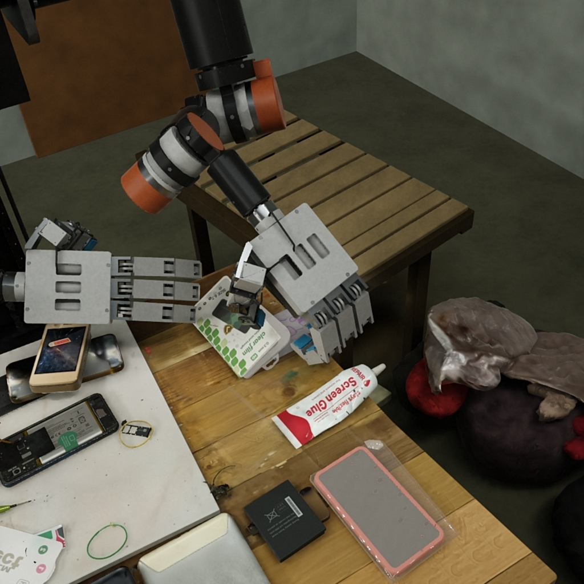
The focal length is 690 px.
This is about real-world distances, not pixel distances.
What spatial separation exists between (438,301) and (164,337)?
1.28 meters

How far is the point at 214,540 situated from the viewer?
2.656ft

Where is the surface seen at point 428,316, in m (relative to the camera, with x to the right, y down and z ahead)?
(0.327, 0.058, 1.658)

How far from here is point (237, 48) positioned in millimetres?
1059

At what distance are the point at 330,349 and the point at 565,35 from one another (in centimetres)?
203.9

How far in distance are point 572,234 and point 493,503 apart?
1124 mm

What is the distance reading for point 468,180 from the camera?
265.8 centimetres

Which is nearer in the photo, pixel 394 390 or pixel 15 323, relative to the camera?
pixel 15 323

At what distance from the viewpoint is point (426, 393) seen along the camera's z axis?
1.60 meters

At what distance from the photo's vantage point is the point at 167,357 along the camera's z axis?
104.3cm

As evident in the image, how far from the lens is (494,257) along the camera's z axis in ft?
7.60

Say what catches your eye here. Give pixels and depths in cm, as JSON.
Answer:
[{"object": "battery", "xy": [291, 520], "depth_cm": 82.2}, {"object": "pink phone case", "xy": [384, 489], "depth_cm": 84.5}, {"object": "gold phone", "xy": [49, 372], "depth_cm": 96.5}, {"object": "plastic bag", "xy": [461, 324], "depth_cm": 160.3}, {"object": "white glue tube", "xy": [337, 393], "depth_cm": 94.3}]

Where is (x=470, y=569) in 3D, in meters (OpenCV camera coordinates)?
(0.202, 0.313, 0.776)

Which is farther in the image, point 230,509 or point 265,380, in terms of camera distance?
point 265,380

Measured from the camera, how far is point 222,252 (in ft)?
7.93

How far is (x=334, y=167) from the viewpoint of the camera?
173.9 centimetres

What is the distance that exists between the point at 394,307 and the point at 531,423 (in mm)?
704
